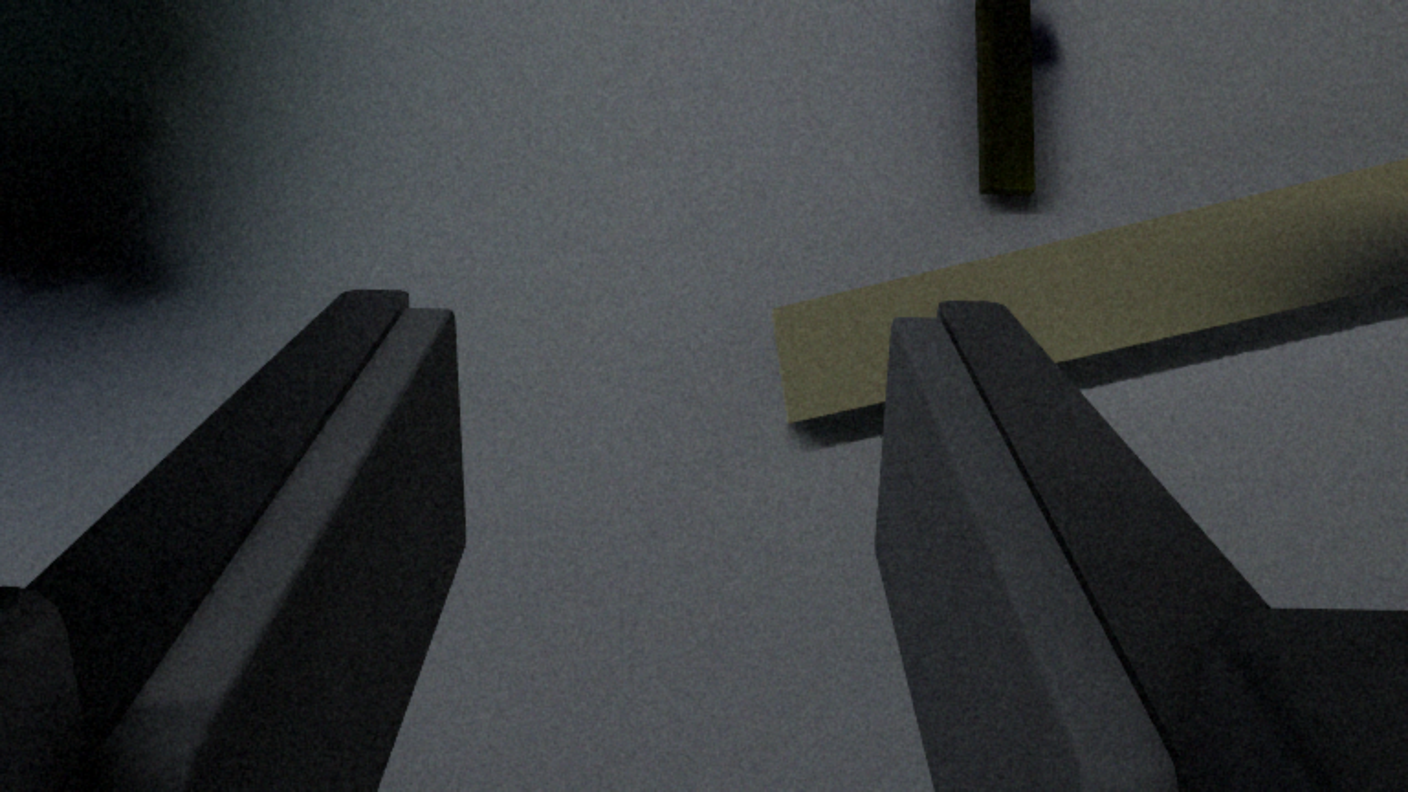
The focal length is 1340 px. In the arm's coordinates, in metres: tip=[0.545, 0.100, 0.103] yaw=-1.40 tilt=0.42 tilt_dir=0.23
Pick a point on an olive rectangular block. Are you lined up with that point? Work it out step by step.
Olive rectangular block: pixel (1000, 134)
Where the gripper would land: (711, 447)
Error right in the picture ≈ 0.050 m
Error up in the picture ≈ 0.056 m
Picture right, in the arm's axes = (cos(yaw), sin(yaw)) = (cos(-1.40), sin(-1.40)) = (0.170, -0.985)
Picture up, in the arm's axes = (-sin(yaw), cos(yaw)) = (0.985, 0.170)
Move = error right × picture right + error up × picture up = 0.050 × (0.170, -0.985) + 0.056 × (0.985, 0.170) = (0.064, -0.040) m
New position = tip + move = (0.545, 0.100) + (0.064, -0.040) = (0.609, 0.060) m
Length of the move = √(0.064² + (-0.040)²) = 0.075 m
Lined up (within 0.02 m)? 0.075 ≥ 0.02, so no
